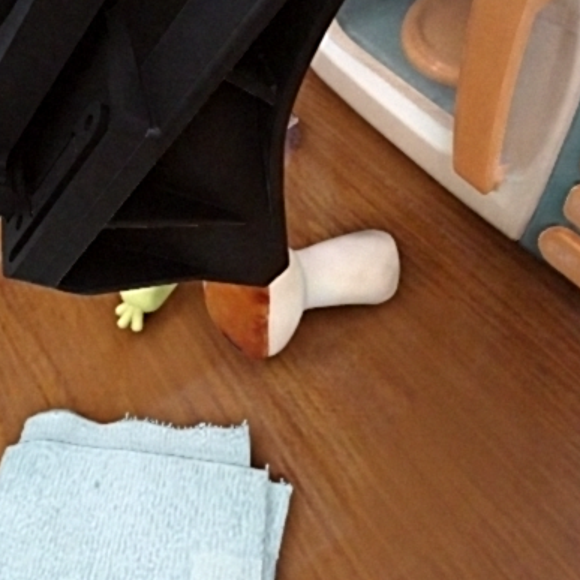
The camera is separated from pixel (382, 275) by 27 centimetres.
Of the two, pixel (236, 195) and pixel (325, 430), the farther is pixel (325, 430).
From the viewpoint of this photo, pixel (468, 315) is 27 centimetres away.
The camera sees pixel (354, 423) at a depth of 25 centimetres.
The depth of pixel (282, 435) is 25 centimetres.
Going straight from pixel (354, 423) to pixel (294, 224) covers 10 centimetres.
